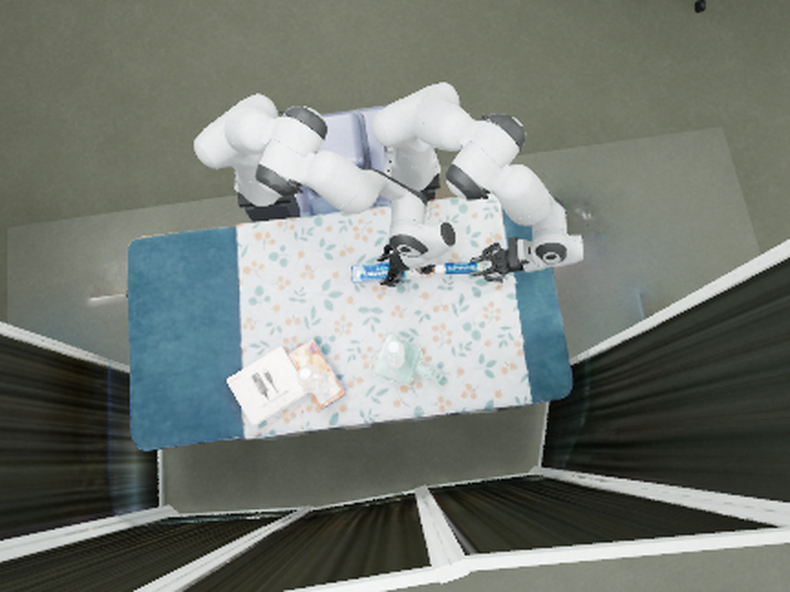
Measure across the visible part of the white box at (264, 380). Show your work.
Real size ≈ 16.5 cm
Edge pixels: (254, 363), (282, 409)
Size in the image = sqrt((282 - 254)^2 + (409 - 363)^2) = 54 px
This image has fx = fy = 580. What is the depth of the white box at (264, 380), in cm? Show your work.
Distance = focal length * real size / size in the image = 580 * 16.5 / 54 = 177.2 cm
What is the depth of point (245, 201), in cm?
192.7
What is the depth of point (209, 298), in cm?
188.0
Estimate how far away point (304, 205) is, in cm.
232.4
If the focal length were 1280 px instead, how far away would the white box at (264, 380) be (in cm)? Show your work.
Distance = focal length * real size / size in the image = 1280 * 16.5 / 54 = 391.1 cm
